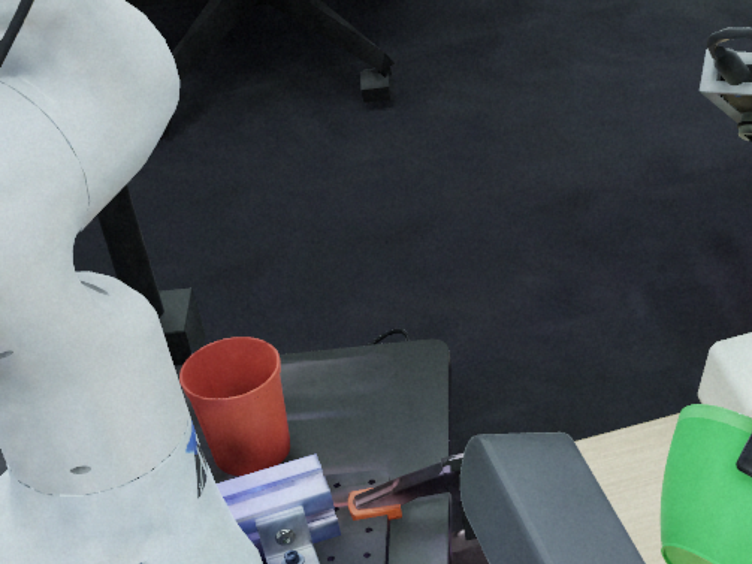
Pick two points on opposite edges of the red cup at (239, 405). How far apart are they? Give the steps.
True span ≈ 6.4 cm
Endpoints: (197, 418), (282, 392)
Span in pixels = √((282 − 197)² + (418 − 392)²) = 89 px
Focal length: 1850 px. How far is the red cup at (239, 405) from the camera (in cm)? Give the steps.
Depth = focal length × true span / span in pixels = 1850 × 6.4 / 89 = 133.0 cm
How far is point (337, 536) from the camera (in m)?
1.30
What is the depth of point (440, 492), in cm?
131.5
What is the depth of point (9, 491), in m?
1.12
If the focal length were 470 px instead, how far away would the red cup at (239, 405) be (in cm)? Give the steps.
Depth = focal length × true span / span in pixels = 470 × 6.4 / 89 = 33.8 cm
